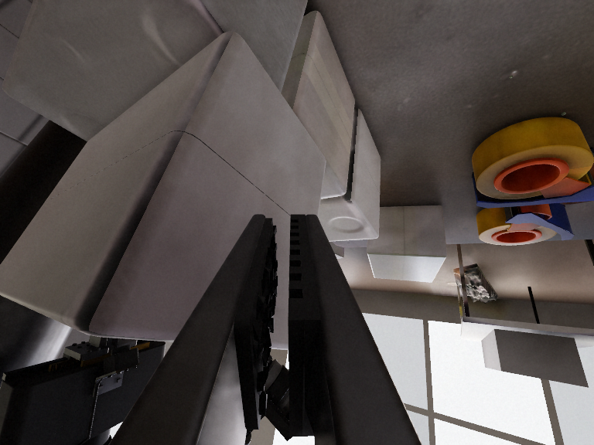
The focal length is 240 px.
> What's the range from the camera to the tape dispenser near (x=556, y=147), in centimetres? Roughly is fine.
28
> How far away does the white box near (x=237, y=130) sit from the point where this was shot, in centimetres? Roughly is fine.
12
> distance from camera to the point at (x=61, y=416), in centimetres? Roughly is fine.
23
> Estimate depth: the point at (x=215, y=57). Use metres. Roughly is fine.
0.12
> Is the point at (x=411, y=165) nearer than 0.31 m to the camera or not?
no
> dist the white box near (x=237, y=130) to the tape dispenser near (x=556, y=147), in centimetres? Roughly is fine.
37
